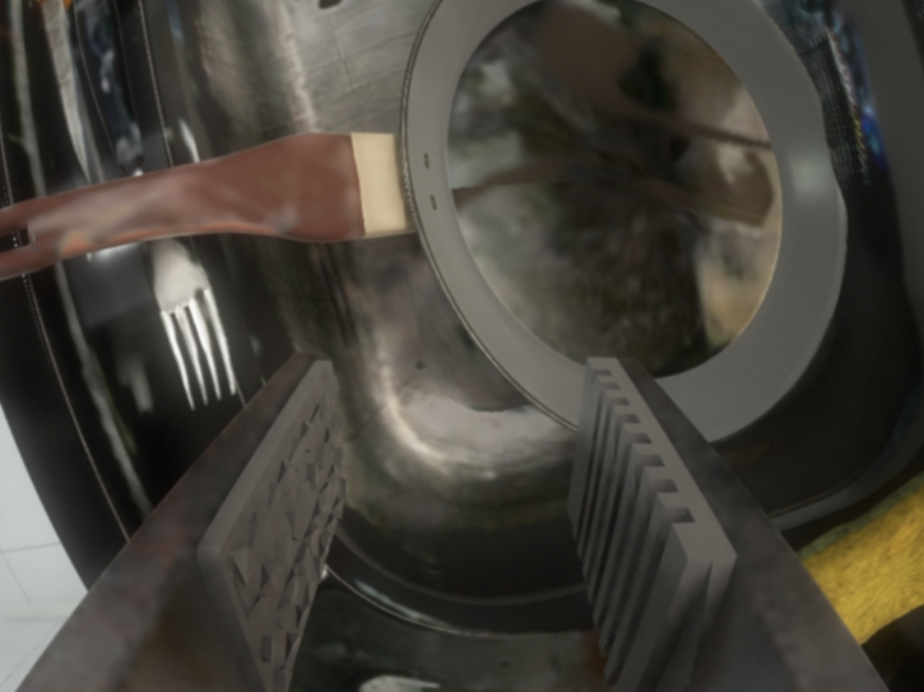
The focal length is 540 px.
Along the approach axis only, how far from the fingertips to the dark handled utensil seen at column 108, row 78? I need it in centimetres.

10.1cm

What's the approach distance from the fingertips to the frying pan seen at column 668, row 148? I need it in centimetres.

22.5cm

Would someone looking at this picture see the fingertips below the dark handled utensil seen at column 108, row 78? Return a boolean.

true

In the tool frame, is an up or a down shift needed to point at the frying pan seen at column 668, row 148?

up

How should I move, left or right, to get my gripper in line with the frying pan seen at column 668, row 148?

right

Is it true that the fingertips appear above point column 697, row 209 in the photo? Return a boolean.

false

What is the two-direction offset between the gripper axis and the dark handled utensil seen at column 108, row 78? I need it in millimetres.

121mm left, 76mm up

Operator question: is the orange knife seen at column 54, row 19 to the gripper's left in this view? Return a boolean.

true

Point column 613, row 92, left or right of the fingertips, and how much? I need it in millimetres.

76mm right

